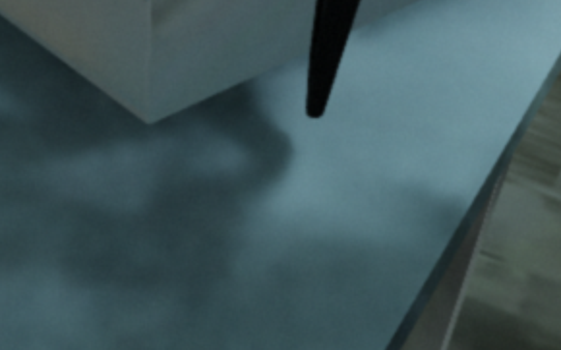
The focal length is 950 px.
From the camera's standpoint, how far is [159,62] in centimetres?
24.8

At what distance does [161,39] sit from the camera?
0.244 m

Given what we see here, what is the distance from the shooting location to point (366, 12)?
1.013ft

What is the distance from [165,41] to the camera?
245 millimetres

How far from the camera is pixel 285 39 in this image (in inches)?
11.17

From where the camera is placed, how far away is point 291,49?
0.946 feet
